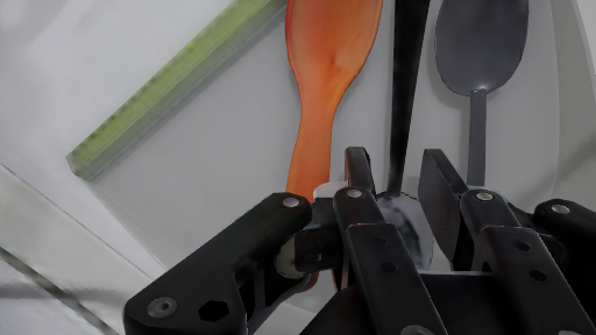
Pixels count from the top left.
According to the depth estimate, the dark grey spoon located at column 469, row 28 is 16.3 cm from the camera.
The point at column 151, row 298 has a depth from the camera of 8.5 cm.
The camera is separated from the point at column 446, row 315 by 8.5 cm.
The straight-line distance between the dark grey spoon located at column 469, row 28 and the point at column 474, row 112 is 3.2 cm.
